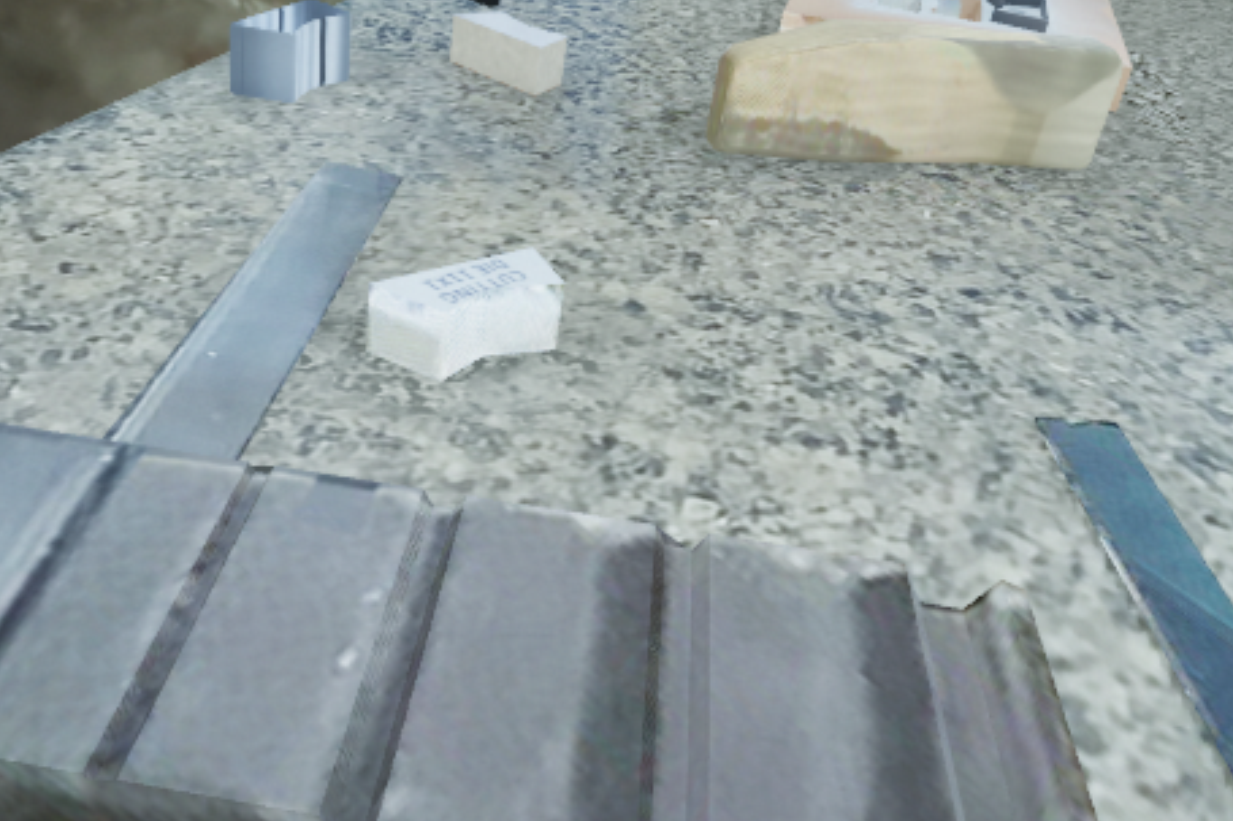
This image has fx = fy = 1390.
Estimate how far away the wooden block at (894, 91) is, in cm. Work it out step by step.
Physical size ≈ 14.0 cm
Edge pixels: (715, 86), (1113, 99)
Size in pixels = √((1113 - 715)² + (99 - 86)²) = 398 px
Depth = focal length × physical size / size in pixels = 1390 × 14.0 / 398 = 48.9 cm
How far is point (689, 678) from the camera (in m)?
0.146
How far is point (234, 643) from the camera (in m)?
0.140
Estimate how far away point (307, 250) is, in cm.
38.2
